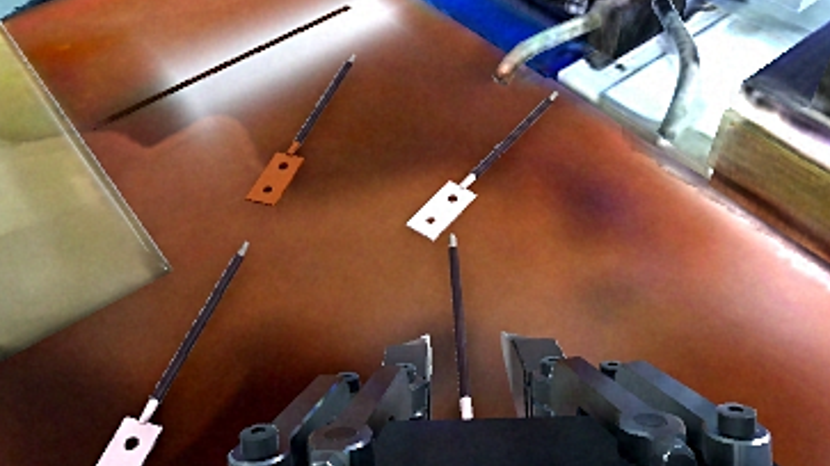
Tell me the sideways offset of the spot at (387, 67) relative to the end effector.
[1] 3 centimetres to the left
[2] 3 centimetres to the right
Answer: [1] 3 centimetres to the left
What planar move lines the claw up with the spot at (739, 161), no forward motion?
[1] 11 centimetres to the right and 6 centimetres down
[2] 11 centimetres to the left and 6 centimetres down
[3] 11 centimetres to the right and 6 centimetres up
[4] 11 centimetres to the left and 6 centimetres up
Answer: [3] 11 centimetres to the right and 6 centimetres up
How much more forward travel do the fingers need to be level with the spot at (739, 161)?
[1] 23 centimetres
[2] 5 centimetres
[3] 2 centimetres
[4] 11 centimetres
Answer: [2] 5 centimetres
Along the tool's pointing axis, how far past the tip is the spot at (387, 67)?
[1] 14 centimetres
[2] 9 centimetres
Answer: [1] 14 centimetres
